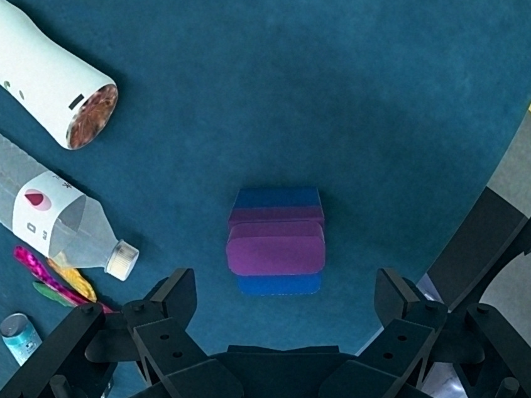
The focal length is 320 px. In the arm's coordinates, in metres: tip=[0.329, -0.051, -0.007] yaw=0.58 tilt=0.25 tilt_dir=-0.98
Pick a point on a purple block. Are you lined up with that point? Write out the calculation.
Purple block: pixel (295, 258)
Going straight down, the gripper lands at: (285, 219)
Offset right in the image ≈ 0.007 m
Offset up in the image ≈ -0.017 m
Image right, in the arm's axes = (cos(yaw), sin(yaw)) = (cos(0.58), sin(0.58)) = (0.836, 0.548)
Image up, in the arm's axes = (-sin(yaw), cos(yaw)) = (-0.548, 0.836)
Move = offset right * image right + offset up * image up = 0.007 * (0.836, 0.548) + (-0.017) * (-0.548, 0.836) = (0.015, -0.010) m
New position = tip + move = (0.329, -0.051) + (0.015, -0.010) = (0.344, -0.061) m
Length of the move = sqrt(0.015^2 + (-0.010)^2) = 0.018 m
Lined up (within 0.02 m)? 0.018 < 0.02, so yes
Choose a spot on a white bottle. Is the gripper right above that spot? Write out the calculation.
White bottle: pixel (3, 48)
Going straight down, the gripper lands at: (285, 219)
Offset right in the image ≈ -0.213 m
Offset up in the image ≈ 0.141 m
Image right, in the arm's axes = (cos(yaw), sin(yaw)) = (cos(0.58), sin(0.58)) = (0.836, 0.548)
Image up, in the arm's axes = (-sin(yaw), cos(yaw)) = (-0.548, 0.836)
Move = offset right * image right + offset up * image up = -0.213 * (0.836, 0.548) + 0.141 * (-0.548, 0.836) = (-0.255, 0.001) m
New position = tip + move = (0.329, -0.051) + (-0.255, 0.001) = (0.074, -0.050) m
Length of the move = sqrt((-0.255)^2 + 0.001^2) = 0.255 m
Lined up (within 0.02 m)? 0.255 >= 0.02, so no
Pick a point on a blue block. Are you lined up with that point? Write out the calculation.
Blue block: pixel (251, 195)
Going straight down, the gripper lands at: (285, 219)
Offset right in the image ≈ -0.027 m
Offset up in the image ≈ 0.000 m
Image right, in the arm's axes = (cos(yaw), sin(yaw)) = (cos(0.58), sin(0.58)) = (0.836, 0.548)
Image up, in the arm's axes = (-sin(yaw), cos(yaw)) = (-0.548, 0.836)
Move = offset right * image right + offset up * image up = -0.027 * (0.836, 0.548) + 0.000 * (-0.548, 0.836) = (-0.023, -0.015) m
New position = tip + move = (0.329, -0.051) + (-0.023, -0.015) = (0.306, -0.066) m
Length of the move = sqrt((-0.023)^2 + (-0.015)^2) = 0.027 m
Lined up (within 0.02 m)? 0.027 >= 0.02, so no
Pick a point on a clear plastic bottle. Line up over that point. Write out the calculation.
Clear plastic bottle: pixel (0, 194)
Going straight down, the gripper lands at: (285, 219)
Offset right in the image ≈ -0.249 m
Offset up in the image ≈ 0.022 m
Image right, in the arm's axes = (cos(yaw), sin(yaw)) = (cos(0.58), sin(0.58)) = (0.836, 0.548)
Image up, in the arm's axes = (-sin(yaw), cos(yaw)) = (-0.548, 0.836)
Move = offset right * image right + offset up * image up = -0.249 * (0.836, 0.548) + 0.022 * (-0.548, 0.836) = (-0.220, -0.118) m
New position = tip + move = (0.329, -0.051) + (-0.220, -0.118) = (0.109, -0.169) m
Length of the move = sqrt((-0.220)^2 + (-0.118)^2) = 0.250 m
Lined up before moving (within 0.02 m)? 0.250 >= 0.02, so no
